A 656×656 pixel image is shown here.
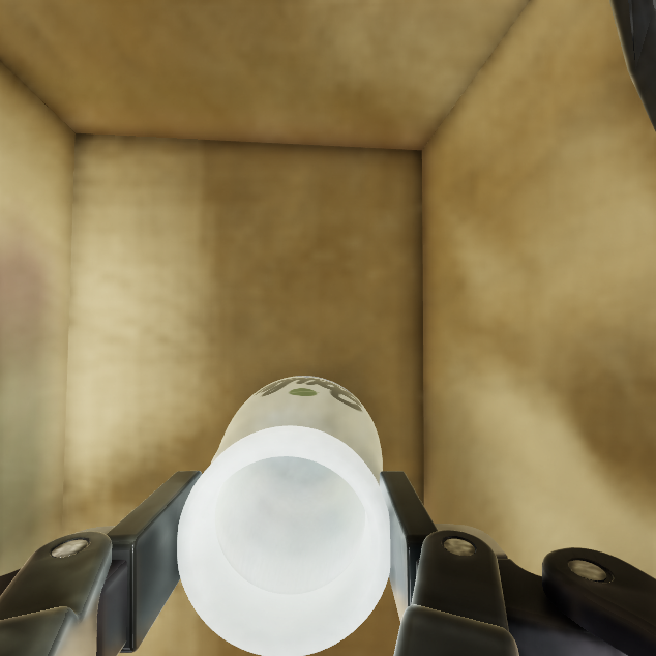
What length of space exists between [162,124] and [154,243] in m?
0.063

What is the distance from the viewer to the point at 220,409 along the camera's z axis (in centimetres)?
20.1

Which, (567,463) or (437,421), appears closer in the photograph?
(567,463)

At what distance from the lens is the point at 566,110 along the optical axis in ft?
0.341

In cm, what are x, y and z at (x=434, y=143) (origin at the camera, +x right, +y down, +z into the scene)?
(5.9, -10.3, 19.8)

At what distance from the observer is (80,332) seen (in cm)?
19.6

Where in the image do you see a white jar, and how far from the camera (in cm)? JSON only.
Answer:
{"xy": [314, 514], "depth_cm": 16.3}

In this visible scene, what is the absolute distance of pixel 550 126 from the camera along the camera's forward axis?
11.0cm

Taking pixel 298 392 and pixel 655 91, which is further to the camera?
pixel 298 392

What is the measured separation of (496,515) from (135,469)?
0.183 m

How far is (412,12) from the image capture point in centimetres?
12.5

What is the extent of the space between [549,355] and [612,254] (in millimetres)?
34

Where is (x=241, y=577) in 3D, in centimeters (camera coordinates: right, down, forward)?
(-2.4, 7.0, 9.9)

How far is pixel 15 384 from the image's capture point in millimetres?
157

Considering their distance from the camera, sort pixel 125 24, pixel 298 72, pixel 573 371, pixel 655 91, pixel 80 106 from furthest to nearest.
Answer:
pixel 80 106, pixel 298 72, pixel 125 24, pixel 573 371, pixel 655 91

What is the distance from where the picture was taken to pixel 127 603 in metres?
0.066

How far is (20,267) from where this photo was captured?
159 mm
